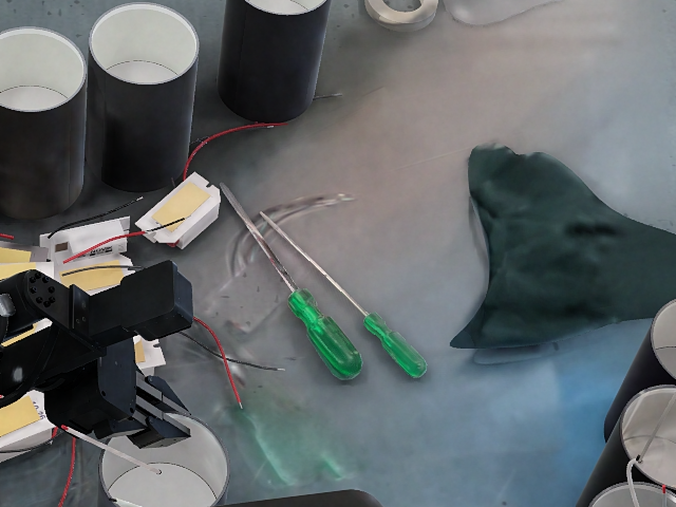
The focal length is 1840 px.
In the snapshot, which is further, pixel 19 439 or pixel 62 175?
pixel 62 175

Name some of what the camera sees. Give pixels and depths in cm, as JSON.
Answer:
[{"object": "small tape roll", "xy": [393, 18], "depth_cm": 201.0}, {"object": "green screwdriver", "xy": [396, 344], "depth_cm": 175.8}, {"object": "driver", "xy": [71, 241], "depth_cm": 175.0}, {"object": "dark green cloth", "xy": [595, 275], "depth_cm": 183.7}, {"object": "lamp housing", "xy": [256, 41], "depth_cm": 182.2}, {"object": "taped white component", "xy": [189, 192], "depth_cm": 181.8}]

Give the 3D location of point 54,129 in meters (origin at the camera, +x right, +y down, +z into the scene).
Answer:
(-0.263, -0.115, 1.706)

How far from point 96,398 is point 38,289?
0.11 metres

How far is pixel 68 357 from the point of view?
1373 millimetres

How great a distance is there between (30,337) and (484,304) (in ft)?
1.78

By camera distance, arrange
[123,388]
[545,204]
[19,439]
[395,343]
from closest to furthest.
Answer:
[123,388] → [19,439] → [395,343] → [545,204]

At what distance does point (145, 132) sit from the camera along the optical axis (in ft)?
5.80

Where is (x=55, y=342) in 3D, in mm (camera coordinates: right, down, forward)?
(-210, 66, 1366)

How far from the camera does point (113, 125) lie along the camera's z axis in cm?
176.8

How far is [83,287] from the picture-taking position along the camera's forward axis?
1.74 meters

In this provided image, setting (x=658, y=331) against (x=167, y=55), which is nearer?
(x=658, y=331)

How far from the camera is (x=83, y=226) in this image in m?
1.76

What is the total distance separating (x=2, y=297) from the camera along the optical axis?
1309 millimetres

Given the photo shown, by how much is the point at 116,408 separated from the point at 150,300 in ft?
0.35

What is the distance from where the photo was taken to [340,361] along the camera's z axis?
1.73m

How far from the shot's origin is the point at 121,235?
1762 millimetres

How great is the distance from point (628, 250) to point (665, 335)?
18.4 cm
